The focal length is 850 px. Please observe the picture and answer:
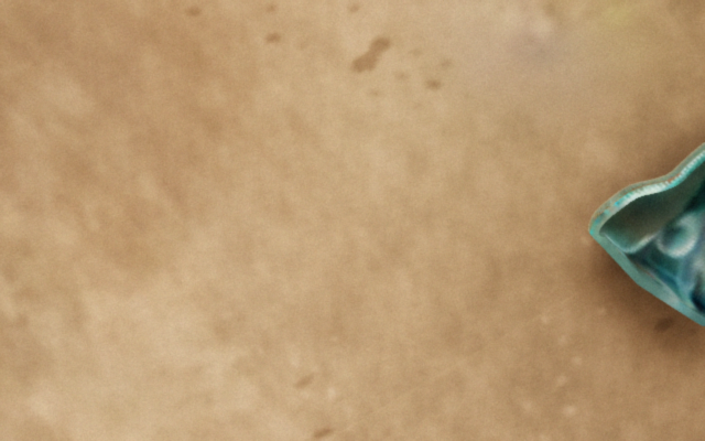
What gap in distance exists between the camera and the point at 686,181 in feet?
0.719

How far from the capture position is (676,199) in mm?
222

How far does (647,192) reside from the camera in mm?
208

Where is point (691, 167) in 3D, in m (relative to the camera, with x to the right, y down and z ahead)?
(0.082, -0.013, 0.206)

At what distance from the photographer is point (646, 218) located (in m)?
0.225

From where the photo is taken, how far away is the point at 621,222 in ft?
0.736

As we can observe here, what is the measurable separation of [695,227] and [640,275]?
23mm

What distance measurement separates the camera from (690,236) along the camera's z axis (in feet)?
0.743

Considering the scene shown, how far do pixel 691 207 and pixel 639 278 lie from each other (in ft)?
0.083

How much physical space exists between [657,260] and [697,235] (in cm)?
1.2

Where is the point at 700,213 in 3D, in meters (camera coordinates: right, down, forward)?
(0.092, -0.002, 0.224)

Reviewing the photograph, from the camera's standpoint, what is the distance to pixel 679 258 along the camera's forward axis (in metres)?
0.228

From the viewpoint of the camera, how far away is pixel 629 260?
0.721 ft

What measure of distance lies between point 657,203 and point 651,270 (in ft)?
0.060

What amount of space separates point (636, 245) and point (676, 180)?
26 mm

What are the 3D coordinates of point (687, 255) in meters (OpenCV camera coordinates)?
(0.090, 0.009, 0.228)

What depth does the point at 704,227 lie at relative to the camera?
0.739 ft

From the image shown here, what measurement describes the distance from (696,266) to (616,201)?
0.121 feet
